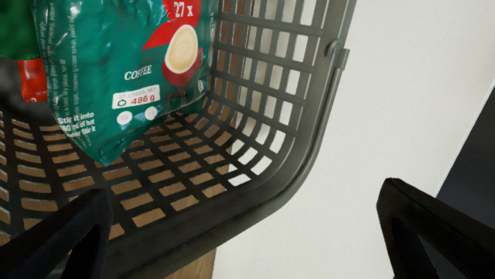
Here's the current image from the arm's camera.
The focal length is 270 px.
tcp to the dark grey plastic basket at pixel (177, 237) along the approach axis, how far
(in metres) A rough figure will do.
0.07
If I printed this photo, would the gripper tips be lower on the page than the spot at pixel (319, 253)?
no
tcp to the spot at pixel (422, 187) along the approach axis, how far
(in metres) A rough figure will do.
0.20
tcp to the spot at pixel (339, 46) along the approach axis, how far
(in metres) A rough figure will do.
0.20
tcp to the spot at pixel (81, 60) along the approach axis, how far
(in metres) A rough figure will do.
0.13
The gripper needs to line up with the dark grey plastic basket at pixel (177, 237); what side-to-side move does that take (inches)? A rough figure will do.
left: 2
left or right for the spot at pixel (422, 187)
right
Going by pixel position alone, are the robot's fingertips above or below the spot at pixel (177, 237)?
above
